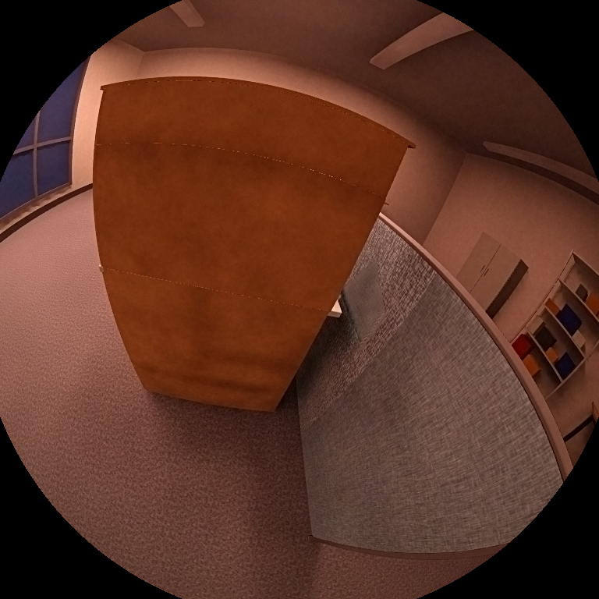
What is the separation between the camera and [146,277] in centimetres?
43.6

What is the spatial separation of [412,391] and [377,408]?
121 mm

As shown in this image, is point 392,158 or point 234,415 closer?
point 392,158

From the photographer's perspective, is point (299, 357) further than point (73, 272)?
No

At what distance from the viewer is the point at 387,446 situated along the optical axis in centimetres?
38.1

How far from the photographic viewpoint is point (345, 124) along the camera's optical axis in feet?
0.954

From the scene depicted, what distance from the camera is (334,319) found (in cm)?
79.8

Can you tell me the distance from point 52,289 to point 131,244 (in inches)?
56.55

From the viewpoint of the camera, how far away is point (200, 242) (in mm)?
405

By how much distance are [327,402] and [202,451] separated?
1.775 ft

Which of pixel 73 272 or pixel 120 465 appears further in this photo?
pixel 73 272

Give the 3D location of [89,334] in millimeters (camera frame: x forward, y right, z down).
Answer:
(809, -1144, 193)

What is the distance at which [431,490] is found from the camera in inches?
9.09

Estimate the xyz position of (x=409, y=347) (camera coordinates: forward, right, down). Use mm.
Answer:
(411, 225, 99)

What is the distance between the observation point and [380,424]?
0.428 metres

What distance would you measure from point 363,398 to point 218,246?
19.62 inches

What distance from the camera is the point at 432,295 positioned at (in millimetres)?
374

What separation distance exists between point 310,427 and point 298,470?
21.0 centimetres

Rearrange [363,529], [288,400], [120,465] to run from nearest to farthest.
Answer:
1. [363,529]
2. [120,465]
3. [288,400]

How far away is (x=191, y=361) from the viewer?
0.643 m

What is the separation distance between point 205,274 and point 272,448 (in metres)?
0.762

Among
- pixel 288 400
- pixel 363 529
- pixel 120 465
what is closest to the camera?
pixel 363 529

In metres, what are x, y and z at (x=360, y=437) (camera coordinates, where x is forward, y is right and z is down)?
(0.478, 0.157, 0.356)
